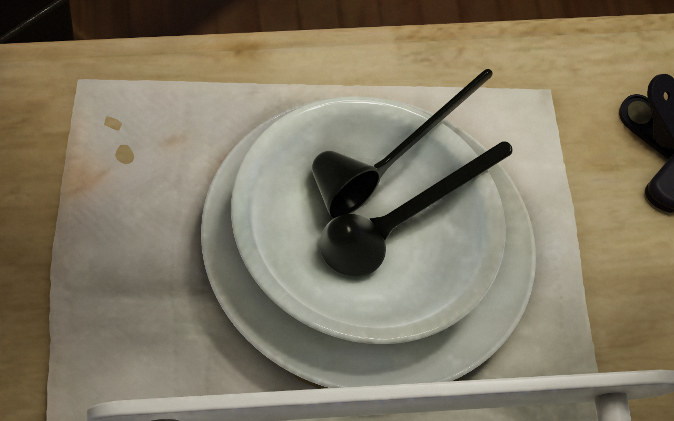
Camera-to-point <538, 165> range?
I'd say 76 centimetres.
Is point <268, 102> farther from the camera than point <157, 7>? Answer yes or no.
no
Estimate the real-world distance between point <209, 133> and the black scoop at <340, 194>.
Approximately 9 centimetres.
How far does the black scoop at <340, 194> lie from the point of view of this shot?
Around 71 centimetres.
